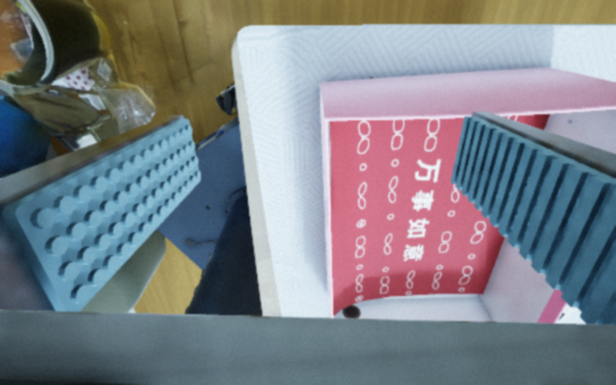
between the spot at pixel (451, 255) and the spot at pixel (431, 171) which is further from camera the spot at pixel (451, 255)
between the spot at pixel (184, 247) and the spot at pixel (371, 258) which is further from camera the spot at pixel (184, 247)
between the spot at pixel (147, 190) and the spot at pixel (444, 237) which is further from camera the spot at pixel (444, 237)
Depth estimate for the spot at pixel (369, 289), please. roughly 0.365 m
Please compute the straight-line distance between the spot at pixel (444, 237) and the spot at pixel (147, 190). roughly 0.323 m
